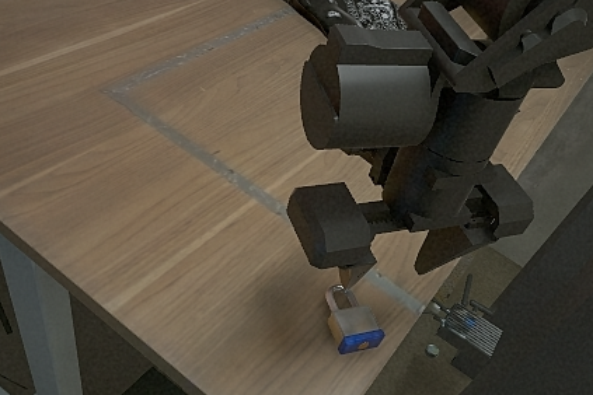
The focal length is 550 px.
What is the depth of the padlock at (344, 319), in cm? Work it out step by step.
Physical span ≈ 4.3 cm
Endpoints: (329, 325), (371, 310)
Span in pixels = √((371 - 329)² + (325 - 310)²) = 45 px
Depth = focal length · physical span / span in pixels = 550 · 4.3 / 45 = 52.6 cm
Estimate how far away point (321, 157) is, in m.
0.70
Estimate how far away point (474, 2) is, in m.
0.29
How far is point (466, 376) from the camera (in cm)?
159.6
